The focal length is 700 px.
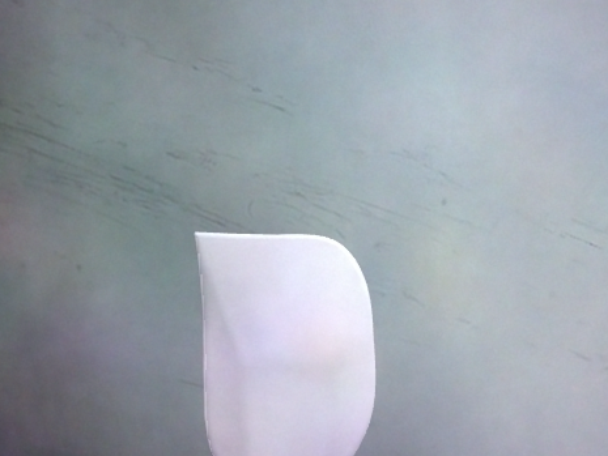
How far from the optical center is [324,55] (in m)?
0.685

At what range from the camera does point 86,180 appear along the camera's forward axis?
69.6 cm

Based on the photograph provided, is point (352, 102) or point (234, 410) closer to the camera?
point (234, 410)

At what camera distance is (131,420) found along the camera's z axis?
78.7 centimetres

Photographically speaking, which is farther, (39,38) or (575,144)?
(575,144)

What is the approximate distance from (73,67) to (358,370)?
579 mm

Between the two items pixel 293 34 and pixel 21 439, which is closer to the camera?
pixel 293 34

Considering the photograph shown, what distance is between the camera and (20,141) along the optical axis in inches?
26.60

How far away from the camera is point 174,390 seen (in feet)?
2.565

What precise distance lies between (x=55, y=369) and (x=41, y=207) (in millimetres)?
184

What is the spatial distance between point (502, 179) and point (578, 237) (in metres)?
0.117

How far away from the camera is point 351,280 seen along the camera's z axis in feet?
0.518

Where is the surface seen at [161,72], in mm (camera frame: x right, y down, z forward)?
(-137, -149, 671)

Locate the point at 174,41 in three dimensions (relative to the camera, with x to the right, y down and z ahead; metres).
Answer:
(-0.123, -0.177, 0.664)

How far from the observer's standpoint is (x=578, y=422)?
2.833ft

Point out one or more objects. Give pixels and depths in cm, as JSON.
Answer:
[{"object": "spatula", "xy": [293, 318], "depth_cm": 15.6}]

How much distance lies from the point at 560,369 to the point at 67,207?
1.935 ft

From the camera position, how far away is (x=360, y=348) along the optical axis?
161 mm
